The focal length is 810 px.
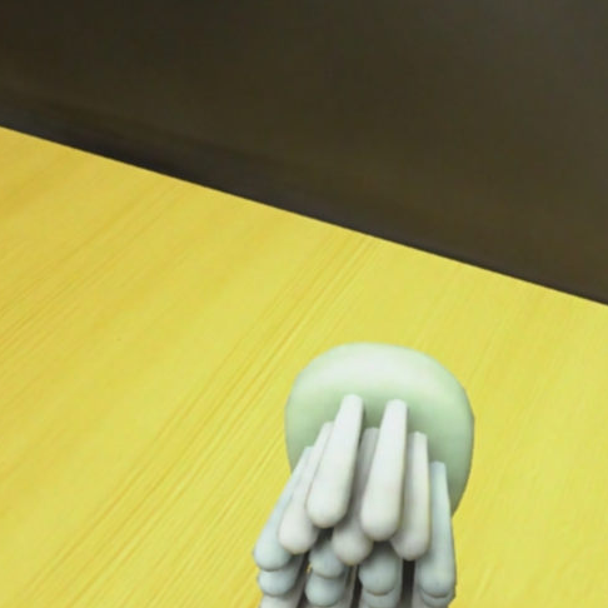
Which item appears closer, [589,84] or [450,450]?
[450,450]

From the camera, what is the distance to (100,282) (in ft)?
1.664

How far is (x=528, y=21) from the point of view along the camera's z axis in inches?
13.51

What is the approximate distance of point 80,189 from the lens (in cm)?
58.6

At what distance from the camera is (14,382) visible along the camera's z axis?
0.445 meters

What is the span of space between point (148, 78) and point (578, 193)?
258mm

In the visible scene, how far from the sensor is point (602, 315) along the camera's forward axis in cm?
46.4

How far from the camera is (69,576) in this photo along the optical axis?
353 millimetres

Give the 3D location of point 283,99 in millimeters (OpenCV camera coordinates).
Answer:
(-11, -116, 475)

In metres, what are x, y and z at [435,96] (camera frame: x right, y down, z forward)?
(0.068, -0.105, 0.419)

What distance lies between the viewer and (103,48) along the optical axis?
0.493 metres

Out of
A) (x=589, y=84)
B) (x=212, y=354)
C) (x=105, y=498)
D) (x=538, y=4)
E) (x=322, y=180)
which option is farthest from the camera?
(x=322, y=180)

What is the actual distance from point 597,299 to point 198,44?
0.893ft

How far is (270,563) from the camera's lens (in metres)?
0.051

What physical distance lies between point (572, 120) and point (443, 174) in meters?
0.098

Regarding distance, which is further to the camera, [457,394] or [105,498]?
[105,498]

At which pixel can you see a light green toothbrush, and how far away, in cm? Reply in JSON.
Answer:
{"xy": [398, 501], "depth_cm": 4.7}

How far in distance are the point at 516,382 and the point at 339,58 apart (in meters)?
0.195
